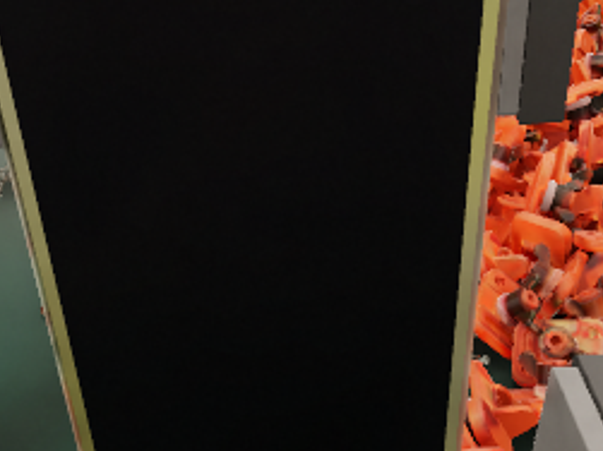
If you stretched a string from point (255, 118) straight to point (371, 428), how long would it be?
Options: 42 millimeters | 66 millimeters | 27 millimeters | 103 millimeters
66 millimeters
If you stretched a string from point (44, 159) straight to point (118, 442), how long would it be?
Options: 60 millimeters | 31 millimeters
60 millimeters
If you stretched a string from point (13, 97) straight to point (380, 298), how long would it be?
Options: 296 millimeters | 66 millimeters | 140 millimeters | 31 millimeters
66 millimeters
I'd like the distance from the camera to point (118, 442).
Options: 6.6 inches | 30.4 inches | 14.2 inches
6.6 inches
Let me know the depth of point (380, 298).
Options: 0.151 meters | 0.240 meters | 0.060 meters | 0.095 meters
0.151 meters
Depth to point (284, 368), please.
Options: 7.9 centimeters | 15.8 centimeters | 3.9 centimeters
15.8 centimeters
